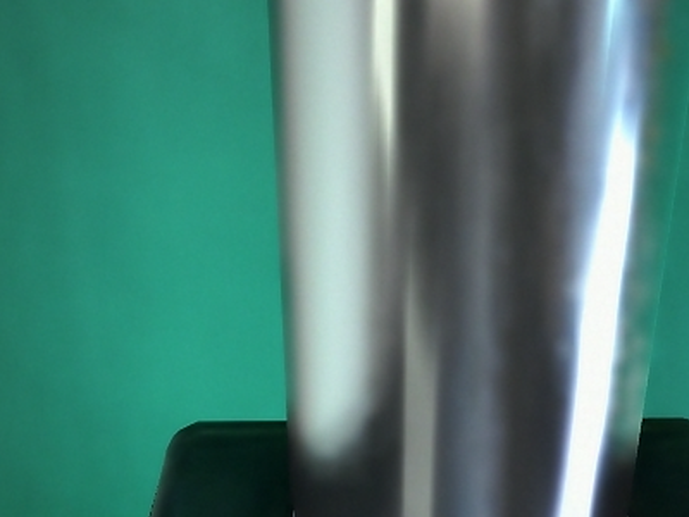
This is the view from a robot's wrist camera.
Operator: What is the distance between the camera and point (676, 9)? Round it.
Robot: around 4 centimeters
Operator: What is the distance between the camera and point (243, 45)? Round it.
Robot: around 13 centimeters
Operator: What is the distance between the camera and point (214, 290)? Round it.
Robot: around 14 centimeters
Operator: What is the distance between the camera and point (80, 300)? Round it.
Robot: around 15 centimeters
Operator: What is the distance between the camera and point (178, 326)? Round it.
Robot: around 15 centimeters
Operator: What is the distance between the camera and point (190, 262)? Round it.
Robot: around 14 centimeters
